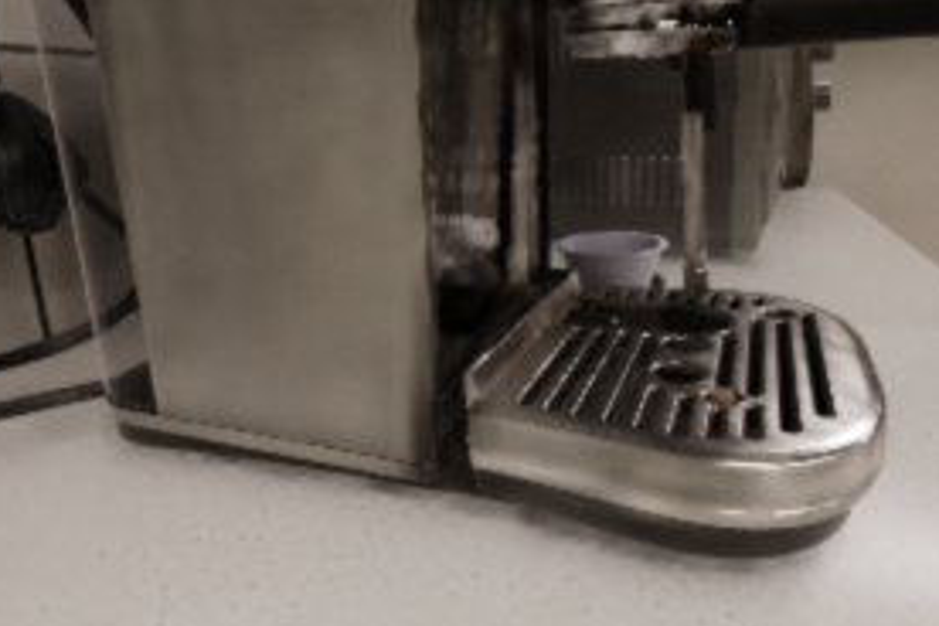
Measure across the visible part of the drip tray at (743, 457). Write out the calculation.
Physical span ≈ 13.7 cm
Opposite edges: (466, 392), (884, 443)
Apparent span = √((884 - 466)² + (443 - 392)²) = 421 px
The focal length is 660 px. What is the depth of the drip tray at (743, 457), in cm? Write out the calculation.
Distance from the camera = focal length × physical span / apparent span = 660 × 13.7 / 421 = 21.5 cm
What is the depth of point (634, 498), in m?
0.211
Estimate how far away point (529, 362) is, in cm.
27.7
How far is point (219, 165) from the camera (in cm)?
24.9
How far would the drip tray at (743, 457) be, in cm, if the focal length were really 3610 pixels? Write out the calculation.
Distance from the camera = focal length × physical span / apparent span = 3610 × 13.7 / 421 = 117.5 cm
